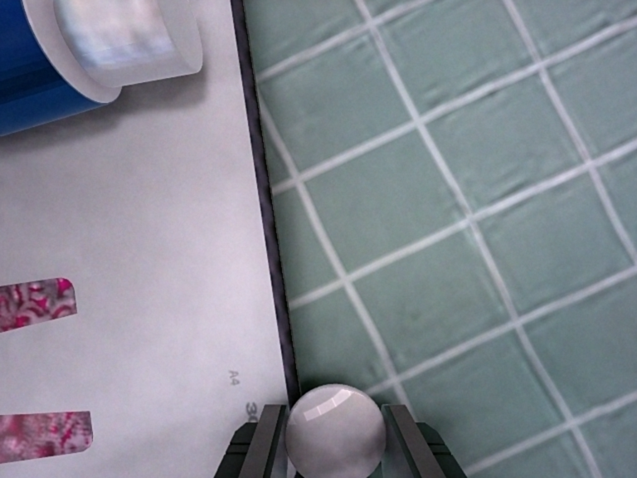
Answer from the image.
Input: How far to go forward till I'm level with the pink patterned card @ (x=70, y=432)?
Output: Ignoring sideways offset, the pink patterned card @ (x=70, y=432) is ahead of the fingertips along the tool axis by 0.012m.
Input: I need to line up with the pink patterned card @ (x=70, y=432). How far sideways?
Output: To line the gripper up with the pink patterned card @ (x=70, y=432), it needs to move 0.085m left.
